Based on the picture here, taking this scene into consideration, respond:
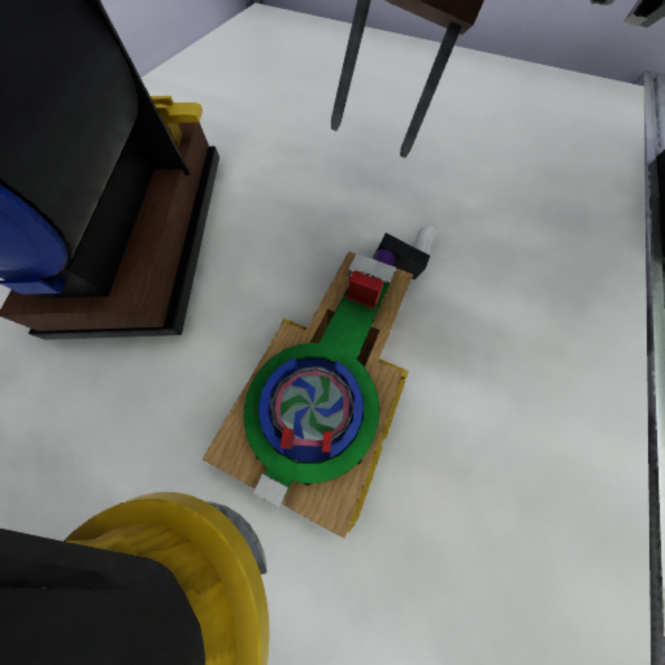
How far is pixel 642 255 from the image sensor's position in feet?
0.86

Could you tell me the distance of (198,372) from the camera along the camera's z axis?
0.21 m

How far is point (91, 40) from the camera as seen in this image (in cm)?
14.8

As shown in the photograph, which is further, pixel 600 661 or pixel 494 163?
pixel 494 163

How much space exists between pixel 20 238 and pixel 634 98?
0.72 meters

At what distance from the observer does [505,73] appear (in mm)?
406

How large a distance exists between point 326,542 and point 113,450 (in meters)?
0.17

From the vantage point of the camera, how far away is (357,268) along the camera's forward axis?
19.5 cm

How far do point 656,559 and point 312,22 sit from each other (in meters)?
0.83

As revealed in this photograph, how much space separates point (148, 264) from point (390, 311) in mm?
189

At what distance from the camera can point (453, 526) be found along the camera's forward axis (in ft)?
0.56

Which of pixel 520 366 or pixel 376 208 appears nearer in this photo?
pixel 520 366

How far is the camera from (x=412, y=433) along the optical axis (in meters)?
0.19

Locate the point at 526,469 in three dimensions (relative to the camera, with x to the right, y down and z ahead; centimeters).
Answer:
(14.0, 9.9, 18.3)

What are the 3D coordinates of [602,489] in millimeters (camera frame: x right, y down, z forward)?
(189, 110, 178)

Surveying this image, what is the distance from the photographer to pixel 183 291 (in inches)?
8.74

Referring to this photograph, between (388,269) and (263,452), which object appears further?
(388,269)

